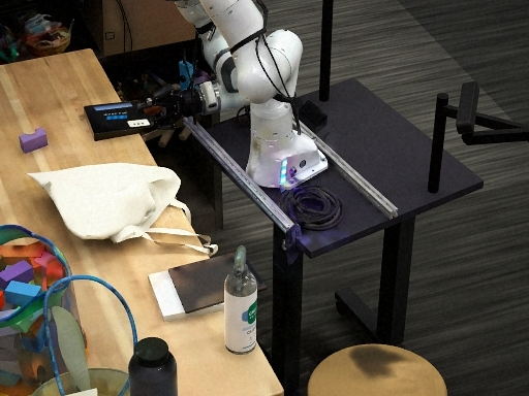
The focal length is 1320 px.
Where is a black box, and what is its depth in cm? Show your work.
Location: (101, 123)
Edges: (87, 124), (145, 113)
Span in the image = √((145 − 87)² + (124 − 113)²) = 59 px
Real span ≈ 16.4 cm
Distance = focal length × real span / span in the image = 1320 × 16.4 / 59 = 366.9 cm
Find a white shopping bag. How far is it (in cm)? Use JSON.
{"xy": [110, 210], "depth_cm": 314.0}
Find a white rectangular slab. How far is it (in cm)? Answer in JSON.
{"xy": [167, 293], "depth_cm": 300.6}
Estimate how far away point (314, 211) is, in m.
3.368
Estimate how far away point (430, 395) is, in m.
3.211
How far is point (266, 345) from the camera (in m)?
4.355
